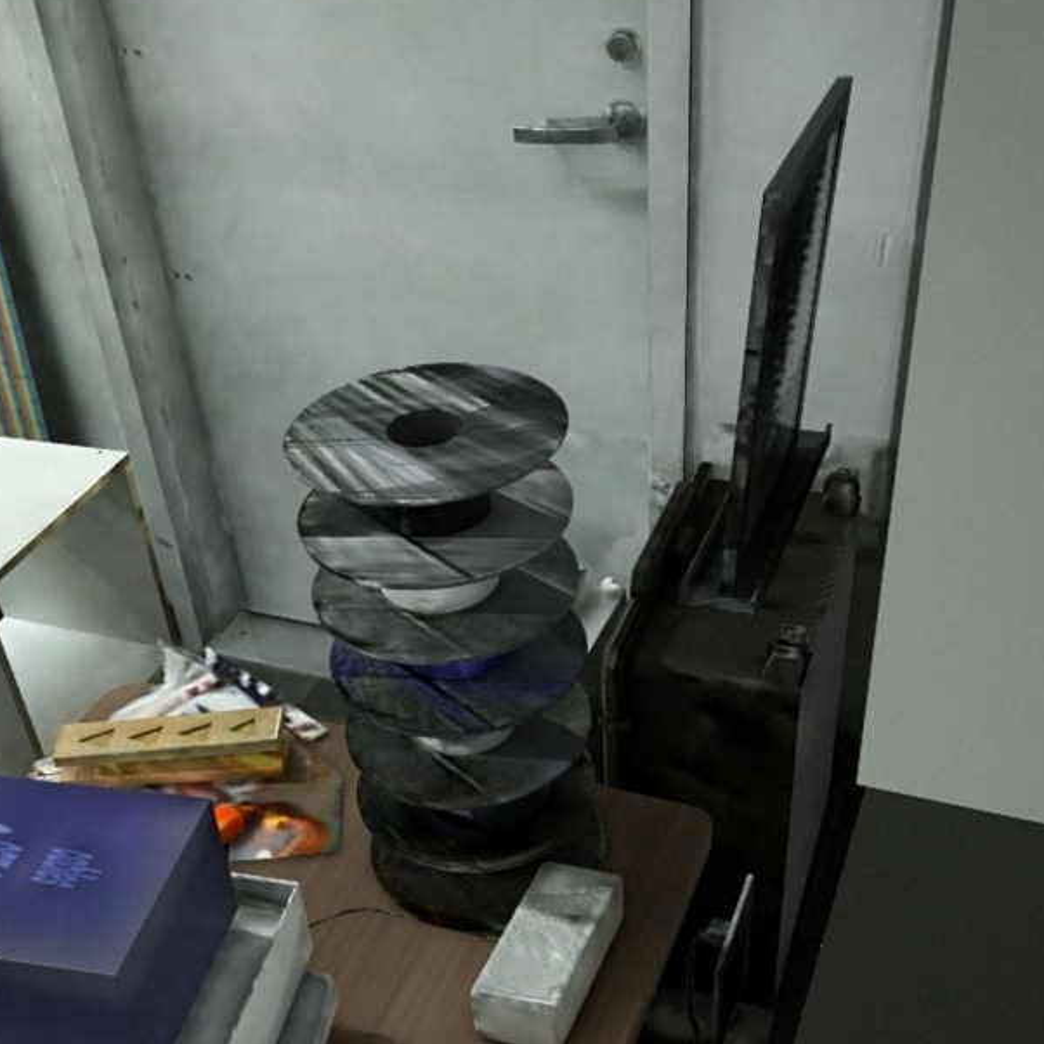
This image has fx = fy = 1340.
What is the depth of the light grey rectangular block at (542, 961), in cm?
106.6
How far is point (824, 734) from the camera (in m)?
1.900
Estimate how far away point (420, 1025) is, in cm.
103.5
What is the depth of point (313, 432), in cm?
95.2
